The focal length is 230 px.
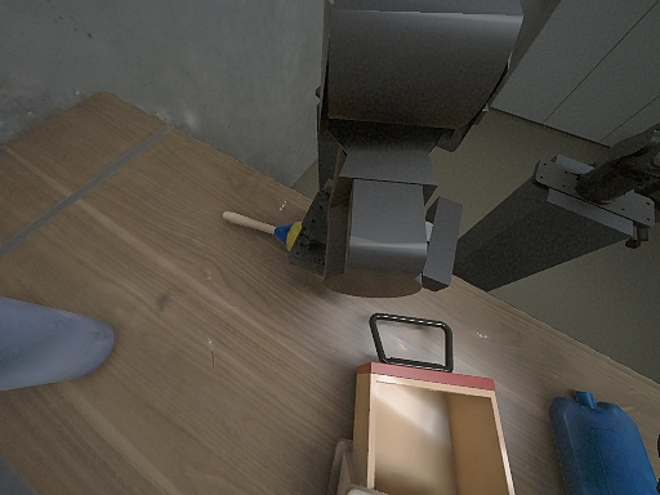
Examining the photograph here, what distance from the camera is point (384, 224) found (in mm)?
105

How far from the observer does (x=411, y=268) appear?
4.09 inches

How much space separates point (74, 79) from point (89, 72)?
1.30 inches

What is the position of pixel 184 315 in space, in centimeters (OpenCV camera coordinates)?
(-20.1, 9.4, 31.7)

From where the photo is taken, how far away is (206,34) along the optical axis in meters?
0.645

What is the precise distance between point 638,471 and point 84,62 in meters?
1.074

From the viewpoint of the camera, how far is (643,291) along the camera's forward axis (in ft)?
4.116

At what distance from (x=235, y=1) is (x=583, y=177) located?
38.62 inches

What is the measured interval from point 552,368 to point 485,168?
170.5 centimetres

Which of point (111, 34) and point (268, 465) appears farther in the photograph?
point (111, 34)

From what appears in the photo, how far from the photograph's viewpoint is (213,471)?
24.8 cm

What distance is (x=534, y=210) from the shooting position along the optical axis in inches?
17.53

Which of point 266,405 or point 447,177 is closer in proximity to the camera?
point 266,405

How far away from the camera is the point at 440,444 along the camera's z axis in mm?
253

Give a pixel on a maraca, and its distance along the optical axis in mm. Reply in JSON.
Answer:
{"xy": [288, 233], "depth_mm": 322}

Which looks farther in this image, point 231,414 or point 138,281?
point 138,281

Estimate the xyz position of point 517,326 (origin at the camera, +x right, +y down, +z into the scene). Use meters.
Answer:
(0.263, 0.111, 0.320)

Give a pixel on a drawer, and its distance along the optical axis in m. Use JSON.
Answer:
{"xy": [393, 433], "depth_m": 0.256}

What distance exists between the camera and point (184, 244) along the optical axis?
1.189 feet
